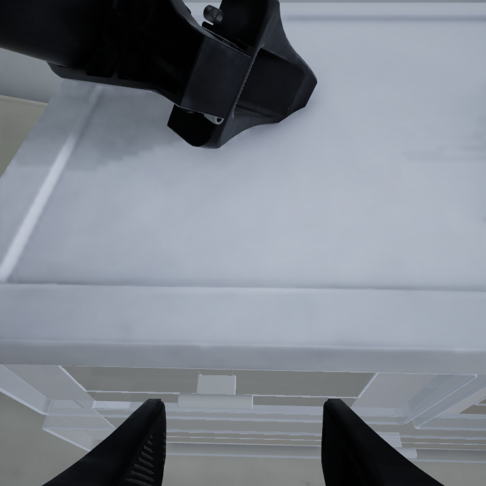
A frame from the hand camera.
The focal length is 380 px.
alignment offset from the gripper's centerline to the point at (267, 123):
1 centimetre right and 10 centimetres up
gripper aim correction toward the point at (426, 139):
8 centimetres right and 9 centimetres up
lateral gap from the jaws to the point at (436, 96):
10 centimetres right
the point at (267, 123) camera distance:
17 centimetres
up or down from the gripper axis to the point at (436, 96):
up
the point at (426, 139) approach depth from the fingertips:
7 centimetres
